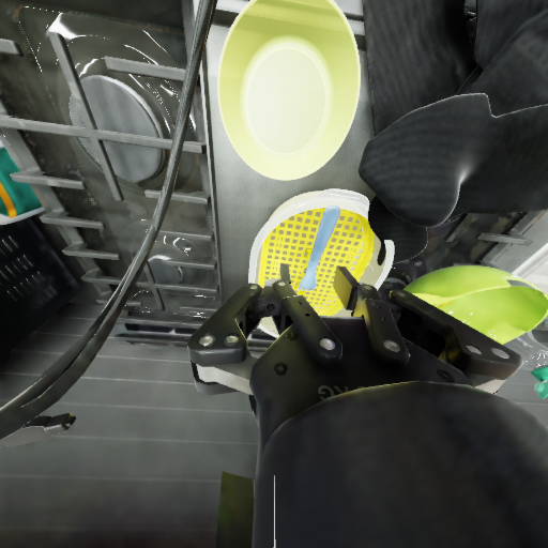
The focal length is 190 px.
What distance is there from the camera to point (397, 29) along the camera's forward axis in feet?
0.52

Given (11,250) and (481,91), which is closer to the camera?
(481,91)

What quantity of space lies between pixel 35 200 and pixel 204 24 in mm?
408

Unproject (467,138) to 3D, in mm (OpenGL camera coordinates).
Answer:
(135, 95, -131)

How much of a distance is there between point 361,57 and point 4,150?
0.45 meters

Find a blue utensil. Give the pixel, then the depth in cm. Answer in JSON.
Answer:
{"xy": [332, 216], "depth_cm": 19.5}

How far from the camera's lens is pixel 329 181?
0.790ft

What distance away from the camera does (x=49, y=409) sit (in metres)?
0.36

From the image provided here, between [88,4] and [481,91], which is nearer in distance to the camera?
[481,91]

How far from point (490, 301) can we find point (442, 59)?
13.95 inches

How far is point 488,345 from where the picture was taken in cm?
8.2

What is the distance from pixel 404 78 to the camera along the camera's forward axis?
0.573 ft

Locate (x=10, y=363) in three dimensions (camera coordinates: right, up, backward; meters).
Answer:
(-0.573, -0.194, -0.408)

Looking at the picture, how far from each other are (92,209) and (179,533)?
1.699ft

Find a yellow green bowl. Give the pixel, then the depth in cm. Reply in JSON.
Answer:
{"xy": [289, 70], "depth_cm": 17.9}

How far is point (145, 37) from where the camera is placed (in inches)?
8.32

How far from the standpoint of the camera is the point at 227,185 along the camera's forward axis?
0.806ft

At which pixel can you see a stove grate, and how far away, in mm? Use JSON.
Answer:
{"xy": [91, 132], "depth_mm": 207}

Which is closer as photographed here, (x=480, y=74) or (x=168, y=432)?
(x=480, y=74)

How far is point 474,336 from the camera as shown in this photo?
86mm
